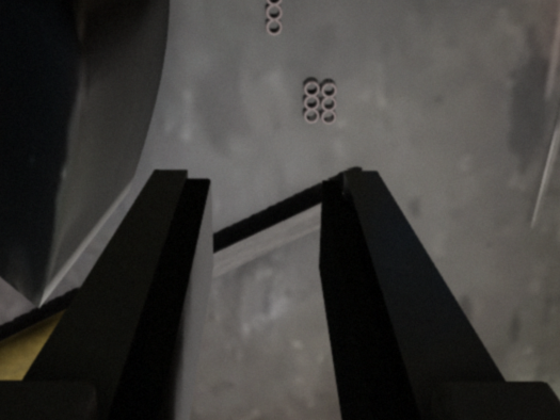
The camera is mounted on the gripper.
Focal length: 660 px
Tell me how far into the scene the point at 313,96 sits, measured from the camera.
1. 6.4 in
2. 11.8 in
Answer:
1
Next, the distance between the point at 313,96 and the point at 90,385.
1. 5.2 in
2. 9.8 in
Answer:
1
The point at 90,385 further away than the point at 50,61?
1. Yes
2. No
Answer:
2
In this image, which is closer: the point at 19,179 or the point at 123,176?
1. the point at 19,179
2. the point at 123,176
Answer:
1
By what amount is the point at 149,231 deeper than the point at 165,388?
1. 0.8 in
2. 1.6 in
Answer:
1
